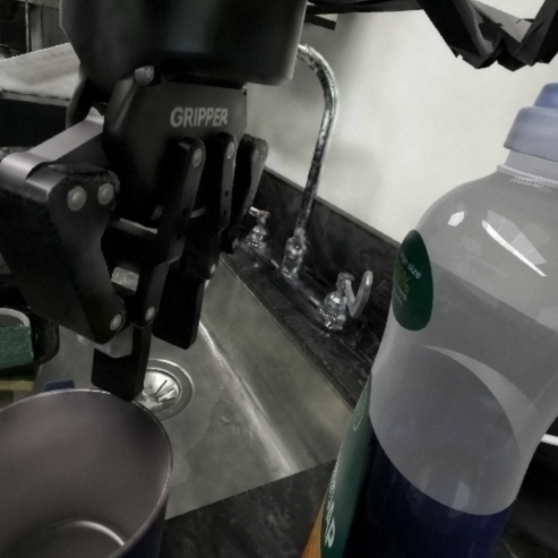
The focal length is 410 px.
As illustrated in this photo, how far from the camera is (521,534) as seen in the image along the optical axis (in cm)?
31.4

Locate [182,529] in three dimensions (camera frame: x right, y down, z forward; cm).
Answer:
(-5.9, 15.0, 26.0)

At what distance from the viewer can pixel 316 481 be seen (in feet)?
1.022

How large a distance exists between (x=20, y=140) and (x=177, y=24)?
629 millimetres

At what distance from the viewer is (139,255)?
136 mm

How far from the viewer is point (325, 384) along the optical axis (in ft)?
1.433

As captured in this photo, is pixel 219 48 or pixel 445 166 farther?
pixel 445 166

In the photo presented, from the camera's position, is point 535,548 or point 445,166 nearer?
point 535,548

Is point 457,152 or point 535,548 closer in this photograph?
point 535,548

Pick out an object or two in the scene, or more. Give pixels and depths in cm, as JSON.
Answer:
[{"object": "faucet spout", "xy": [327, 86], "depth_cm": 46.2}, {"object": "soap bottle", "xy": [415, 454], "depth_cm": 12.9}, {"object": "faucet handle", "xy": [342, 285], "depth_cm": 47.4}]

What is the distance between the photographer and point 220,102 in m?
0.145

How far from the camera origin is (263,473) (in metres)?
0.479

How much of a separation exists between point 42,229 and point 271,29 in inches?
3.14

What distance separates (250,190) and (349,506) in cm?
13.6

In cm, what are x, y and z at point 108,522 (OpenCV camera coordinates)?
(-9.8, 13.8, 24.3)

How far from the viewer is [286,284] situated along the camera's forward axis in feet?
1.804

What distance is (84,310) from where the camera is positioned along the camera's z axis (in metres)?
0.112

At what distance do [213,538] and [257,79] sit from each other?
10.20 inches
